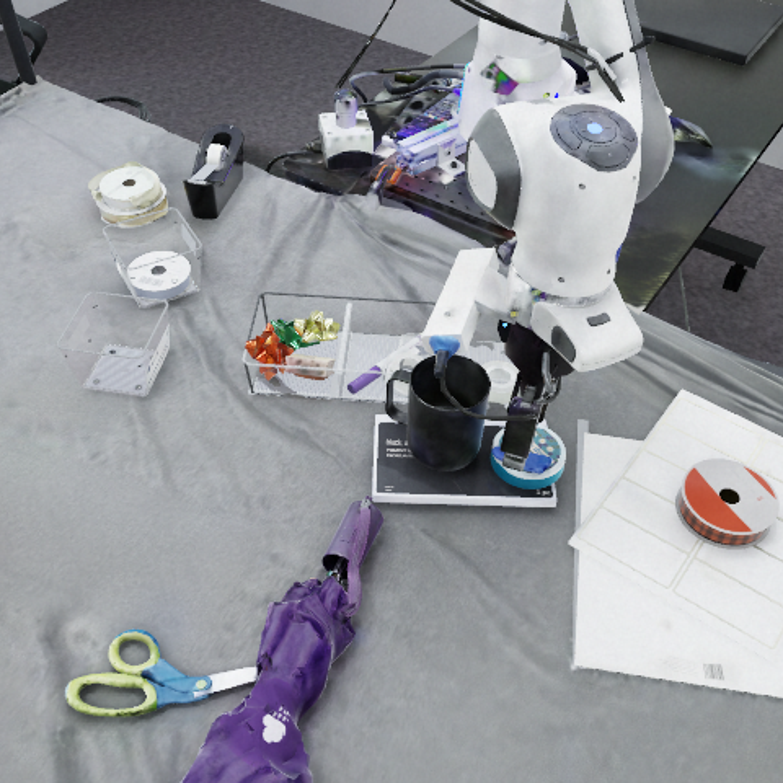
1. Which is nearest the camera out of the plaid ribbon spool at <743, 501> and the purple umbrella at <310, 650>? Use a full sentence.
Of the plaid ribbon spool at <743, 501> and the purple umbrella at <310, 650>, the one in front from the camera's view is the purple umbrella.
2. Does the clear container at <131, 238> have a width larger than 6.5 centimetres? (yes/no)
yes
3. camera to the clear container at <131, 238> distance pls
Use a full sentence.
From the viewpoint of this photo, the clear container at <131, 238> is 121.5 centimetres away.
